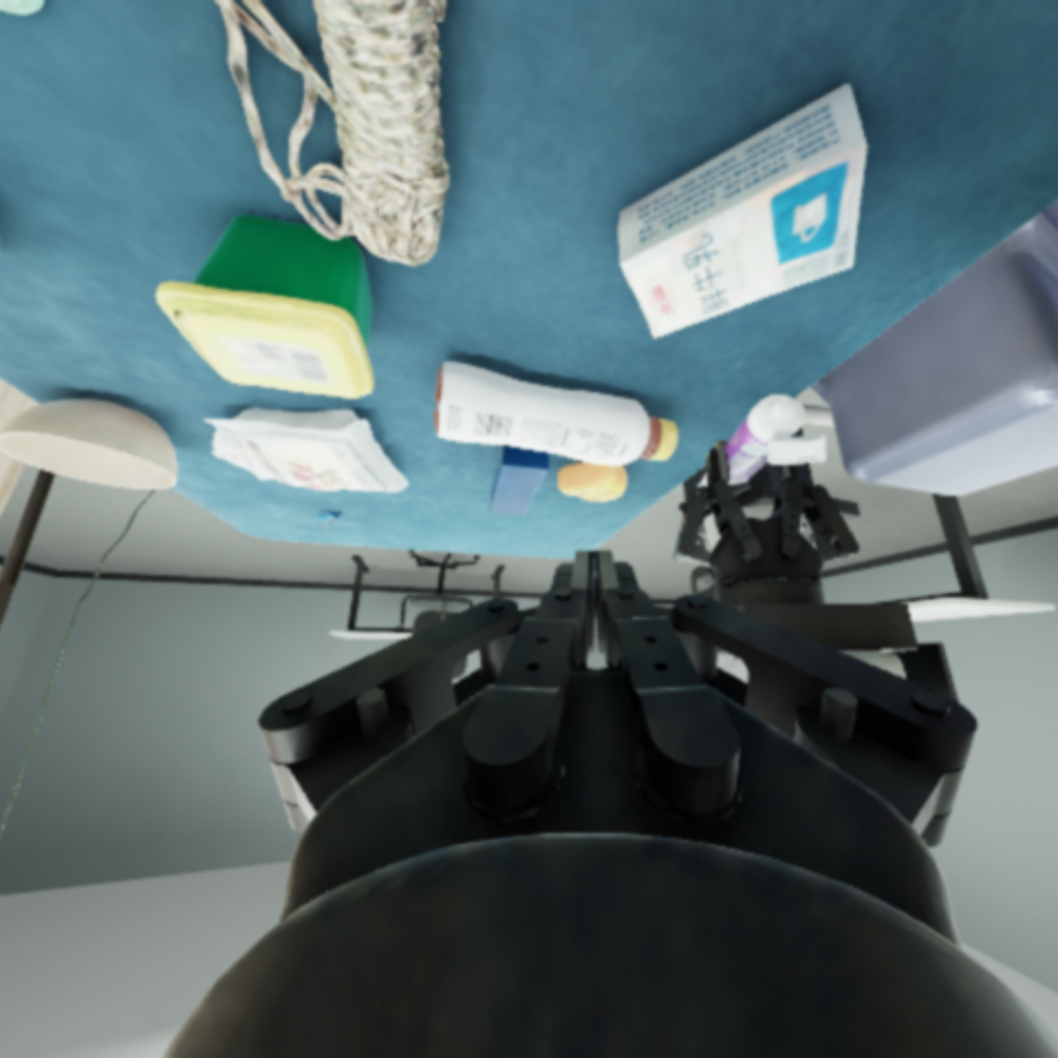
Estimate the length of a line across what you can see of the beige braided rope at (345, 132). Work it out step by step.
Real size ≈ 7.9 cm
Opposite edges: (251, 135), (441, 130)
Apparent size = √((441 − 251)² + (135 − 130)²) = 190 px
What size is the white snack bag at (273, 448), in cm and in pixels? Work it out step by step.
Real size ≈ 16.9 cm
Opposite edges: (214, 447), (381, 451)
Apparent size = √((381 − 214)² + (451 − 447)²) = 167 px
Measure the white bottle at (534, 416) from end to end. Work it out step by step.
Real size ≈ 20.3 cm
Opposite edges: (436, 397), (661, 442)
Apparent size = √((661 − 436)² + (442 − 397)²) = 229 px
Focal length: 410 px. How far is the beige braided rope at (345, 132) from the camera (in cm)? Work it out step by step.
Distance from the camera = focal length × real size ÷ apparent size = 410 × 7.9 ÷ 190 = 17.0 cm
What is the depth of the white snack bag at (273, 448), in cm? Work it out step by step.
Distance from the camera = focal length × real size ÷ apparent size = 410 × 16.9 ÷ 167 = 41.5 cm
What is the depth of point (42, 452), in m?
0.401
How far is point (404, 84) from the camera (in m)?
0.155
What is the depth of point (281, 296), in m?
0.207
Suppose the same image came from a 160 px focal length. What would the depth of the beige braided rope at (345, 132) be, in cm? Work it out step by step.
Distance from the camera = focal length × real size ÷ apparent size = 160 × 7.9 ÷ 190 = 6.7 cm
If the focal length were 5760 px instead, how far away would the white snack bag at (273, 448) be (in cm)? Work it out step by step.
Distance from the camera = focal length × real size ÷ apparent size = 5760 × 16.9 ÷ 167 = 582.9 cm
